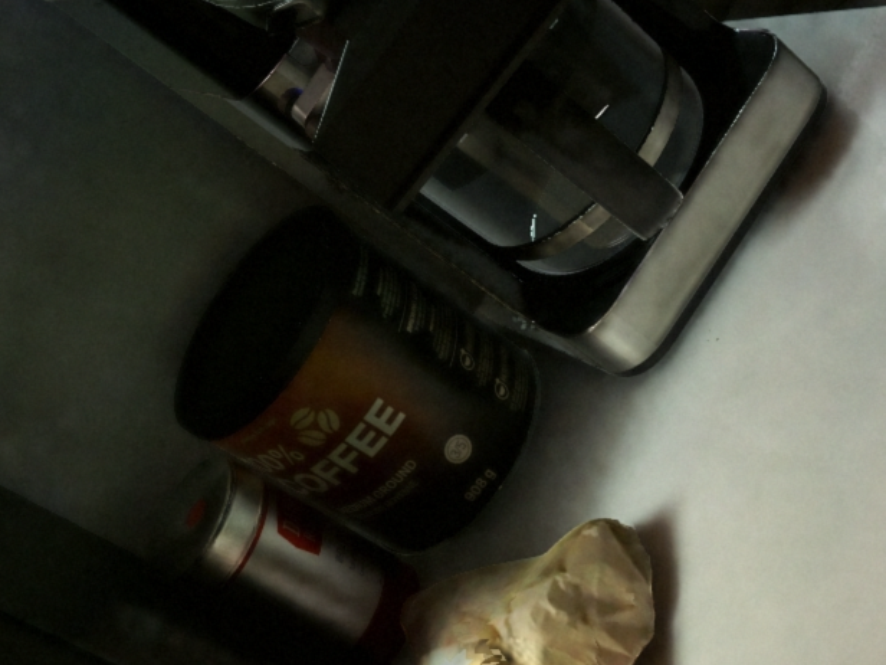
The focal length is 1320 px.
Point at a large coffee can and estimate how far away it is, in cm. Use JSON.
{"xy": [439, 445], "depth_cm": 76.0}
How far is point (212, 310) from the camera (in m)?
0.844
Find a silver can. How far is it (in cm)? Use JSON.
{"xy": [355, 605], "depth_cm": 76.3}
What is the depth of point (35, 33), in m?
0.826
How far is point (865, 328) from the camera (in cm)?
62.0
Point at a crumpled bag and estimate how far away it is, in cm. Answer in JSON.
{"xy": [518, 628], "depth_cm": 61.2}
